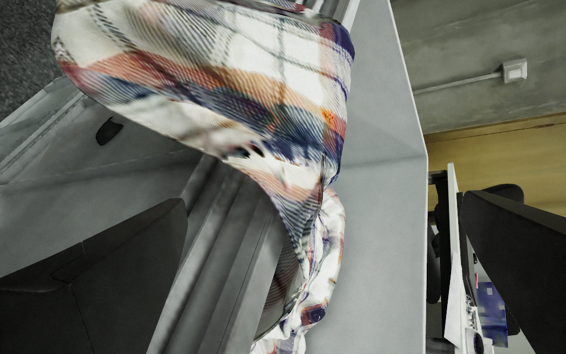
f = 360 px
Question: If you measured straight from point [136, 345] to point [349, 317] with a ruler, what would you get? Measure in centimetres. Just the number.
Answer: 48.6

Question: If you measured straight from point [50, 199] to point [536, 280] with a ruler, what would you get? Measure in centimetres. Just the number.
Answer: 37.6

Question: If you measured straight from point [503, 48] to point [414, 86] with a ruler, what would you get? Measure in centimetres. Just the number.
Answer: 40.9

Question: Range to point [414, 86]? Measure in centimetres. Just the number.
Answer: 185.2

